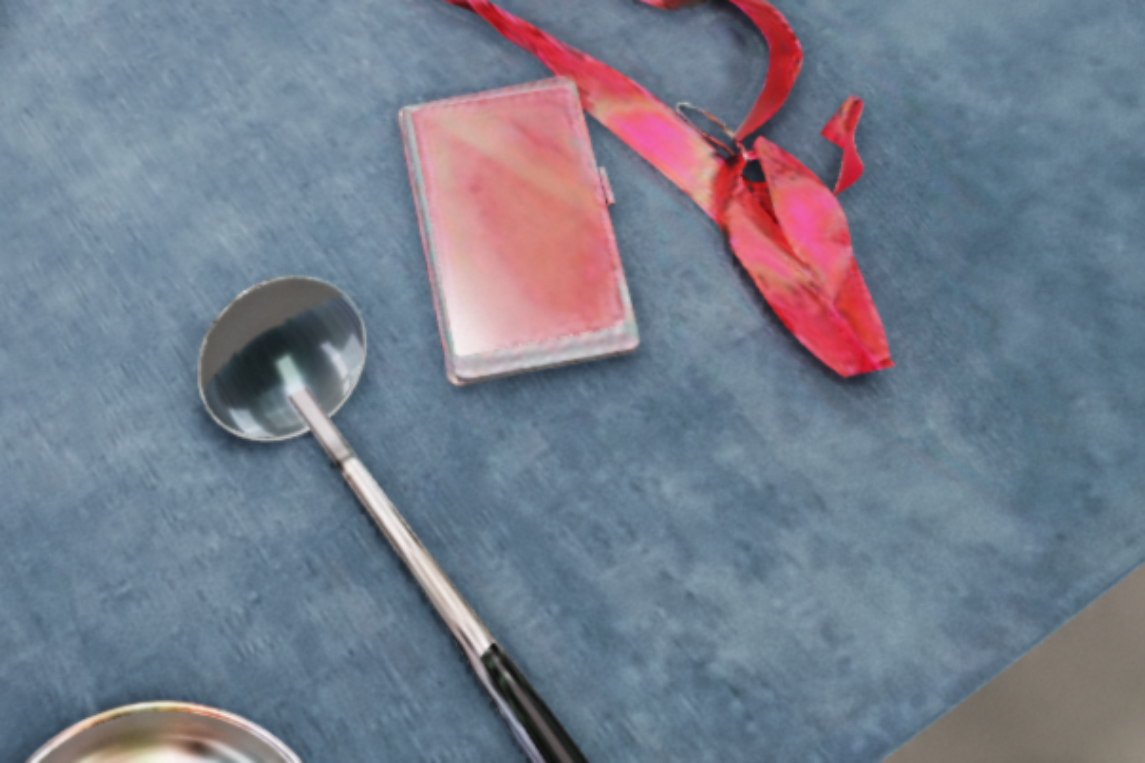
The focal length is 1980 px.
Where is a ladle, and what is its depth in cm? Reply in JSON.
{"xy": [272, 378], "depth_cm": 81.9}
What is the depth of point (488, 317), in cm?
83.9
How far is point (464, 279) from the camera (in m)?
0.84
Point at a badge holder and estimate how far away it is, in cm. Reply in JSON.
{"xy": [500, 198], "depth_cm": 85.9}
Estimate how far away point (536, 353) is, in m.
0.84
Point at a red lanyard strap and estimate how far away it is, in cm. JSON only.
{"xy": [813, 238], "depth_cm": 85.9}
